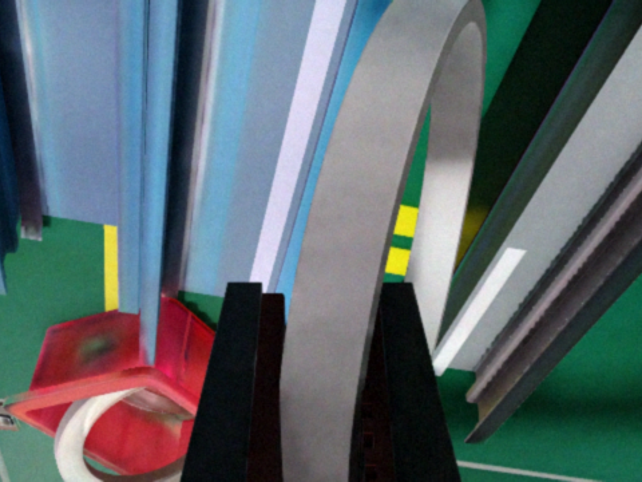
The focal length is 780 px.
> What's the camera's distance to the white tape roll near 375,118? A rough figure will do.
9 centimetres
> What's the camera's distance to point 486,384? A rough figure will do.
41 centimetres
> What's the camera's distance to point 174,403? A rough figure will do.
48 centimetres
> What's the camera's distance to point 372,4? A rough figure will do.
20 centimetres
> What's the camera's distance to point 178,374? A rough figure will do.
38 centimetres
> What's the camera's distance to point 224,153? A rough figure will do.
31 centimetres
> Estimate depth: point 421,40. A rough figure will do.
9 centimetres
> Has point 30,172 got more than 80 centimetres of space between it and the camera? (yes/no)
no
